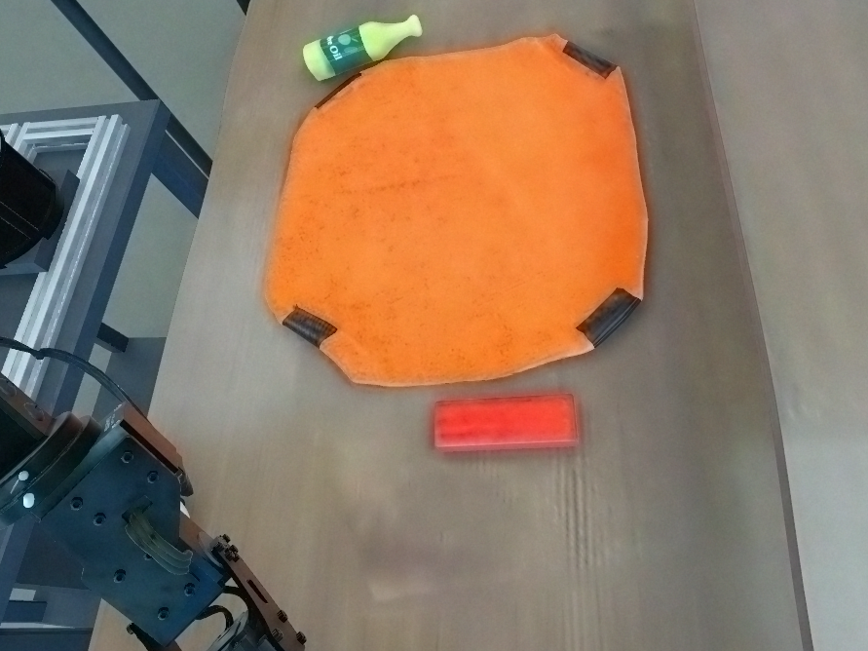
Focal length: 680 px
The camera is separated from the orange cloth at x=408, y=277 by 49.5 centimetres.
The physical length of the red block at x=461, y=426 comes to roughly 8.7 centimetres.
The width of the orange cloth at x=408, y=277 is 28.1 centimetres.
Checking the red block at x=461, y=426 against the yellow green bottle at x=358, y=51, the one with less depth is the red block.
Side to side, the width of the red block at x=461, y=426 is about 3.1 centimetres.
